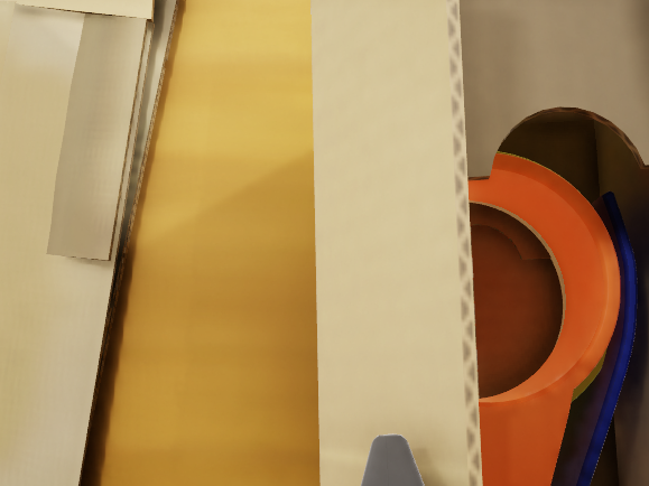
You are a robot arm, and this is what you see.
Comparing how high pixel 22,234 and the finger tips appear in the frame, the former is higher.
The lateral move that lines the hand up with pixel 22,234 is 126 millimeters left.
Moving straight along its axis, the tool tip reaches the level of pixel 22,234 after 145 millimeters.
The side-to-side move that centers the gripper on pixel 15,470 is 124 millimeters left.
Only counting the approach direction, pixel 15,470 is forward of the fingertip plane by 80 millimeters.
